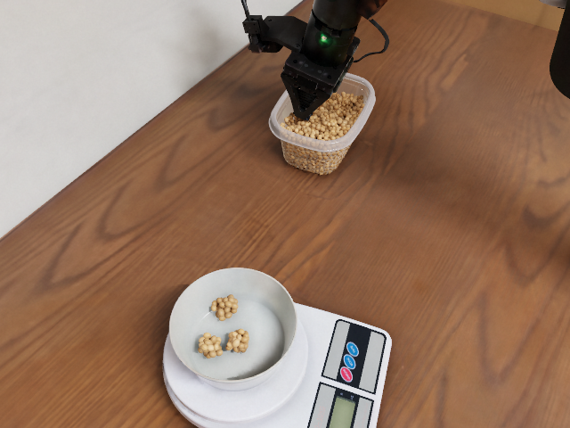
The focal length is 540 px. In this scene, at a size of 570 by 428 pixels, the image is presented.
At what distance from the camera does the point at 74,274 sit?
642 millimetres

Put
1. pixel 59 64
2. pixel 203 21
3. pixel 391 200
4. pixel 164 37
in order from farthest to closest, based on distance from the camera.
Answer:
pixel 203 21 > pixel 164 37 > pixel 391 200 > pixel 59 64

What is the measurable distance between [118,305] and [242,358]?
175 millimetres

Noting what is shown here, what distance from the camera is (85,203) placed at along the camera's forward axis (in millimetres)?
715

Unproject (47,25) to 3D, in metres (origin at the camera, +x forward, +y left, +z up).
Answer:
(0.606, 0.266, 0.211)

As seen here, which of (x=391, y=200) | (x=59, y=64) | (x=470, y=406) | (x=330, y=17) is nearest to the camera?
(x=470, y=406)

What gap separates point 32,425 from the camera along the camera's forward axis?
0.526 m

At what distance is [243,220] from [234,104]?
0.240 meters

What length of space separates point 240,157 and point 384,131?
0.721ft

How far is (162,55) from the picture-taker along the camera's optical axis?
2.590 feet

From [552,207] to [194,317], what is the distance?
0.489m

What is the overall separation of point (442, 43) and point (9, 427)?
2.868ft

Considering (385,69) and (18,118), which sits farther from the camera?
(385,69)

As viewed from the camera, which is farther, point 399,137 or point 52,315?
point 399,137

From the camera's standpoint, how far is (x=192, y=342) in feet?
1.763

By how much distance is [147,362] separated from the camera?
569mm

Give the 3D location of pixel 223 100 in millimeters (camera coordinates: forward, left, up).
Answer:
(860, 98, 180)

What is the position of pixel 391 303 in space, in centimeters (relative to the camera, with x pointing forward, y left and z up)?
(61.8, -12.1, -10.2)

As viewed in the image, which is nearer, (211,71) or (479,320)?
(479,320)

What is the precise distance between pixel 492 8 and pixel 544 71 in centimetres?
19.8

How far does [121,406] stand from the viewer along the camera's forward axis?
53.9 centimetres

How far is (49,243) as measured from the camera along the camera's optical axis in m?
0.671

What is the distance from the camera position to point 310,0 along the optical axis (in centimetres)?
106.9
